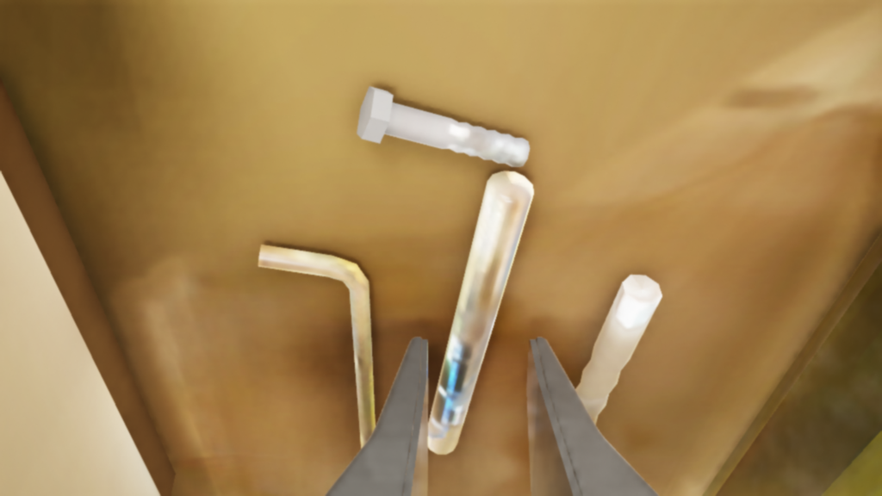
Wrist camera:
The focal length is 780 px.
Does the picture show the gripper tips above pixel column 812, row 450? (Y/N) Y.
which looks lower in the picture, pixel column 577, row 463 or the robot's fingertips Pixel column 577, row 463.
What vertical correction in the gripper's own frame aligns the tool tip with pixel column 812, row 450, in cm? Down by 3.8 centimetres.
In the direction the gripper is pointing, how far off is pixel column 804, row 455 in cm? About 2.4 centimetres.
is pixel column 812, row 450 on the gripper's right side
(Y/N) Y.
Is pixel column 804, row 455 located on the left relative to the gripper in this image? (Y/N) N.
